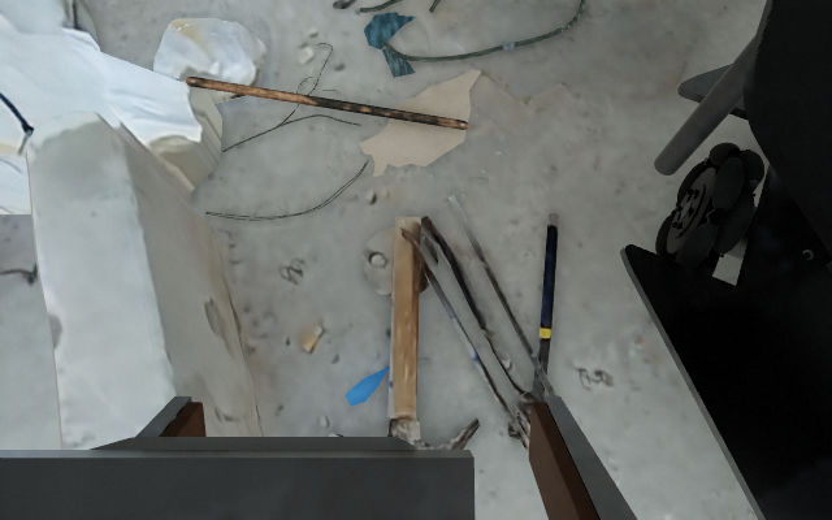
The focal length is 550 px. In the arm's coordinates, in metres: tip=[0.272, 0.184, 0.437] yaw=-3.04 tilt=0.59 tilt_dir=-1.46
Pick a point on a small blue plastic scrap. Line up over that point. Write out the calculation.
Small blue plastic scrap: at (356, 394)
Where the gripper would land: (404, 448)
Error right in the image ≈ -0.047 m
Error up in the image ≈ 0.049 m
Image right, in the arm's axes = (cos(yaw), sin(yaw)) = (cos(-3.04), sin(-3.04)) = (-0.995, -0.101)
Image up, in the arm's axes = (-sin(yaw), cos(yaw)) = (0.101, -0.995)
Move = error right · image right + error up · image up = -0.047 · (-0.995, -0.101) + 0.049 · (0.101, -0.995) = (0.052, -0.044) m
Target = tip + move = (0.272, 0.184) + (0.052, -0.044) = (0.324, 0.140) m
Distance to move = √(0.052² + (-0.044)²) = 0.068 m
Lined up before moving (within 0.02 m)? 0.068 ≥ 0.02, so no
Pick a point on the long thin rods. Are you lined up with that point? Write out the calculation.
Long thin rods: at (515, 320)
Where the gripper would land: (404, 448)
Error right in the image ≈ 0.105 m
Error up in the image ≈ 0.117 m
Image right, in the arm's axes = (cos(yaw), sin(yaw)) = (cos(-3.04), sin(-3.04)) = (-0.995, -0.101)
Image up, in the arm's axes = (-sin(yaw), cos(yaw)) = (0.101, -0.995)
Move = error right · image right + error up · image up = 0.105 · (-0.995, -0.101) + 0.117 · (0.101, -0.995) = (-0.093, -0.127) m
Target = tip + move = (0.272, 0.184) + (-0.093, -0.127) = (0.179, 0.057) m
Distance to move = √((-0.093)² + (-0.127)²) = 0.157 m
Lined up (within 0.02 m)? 0.157 ≥ 0.02, so no
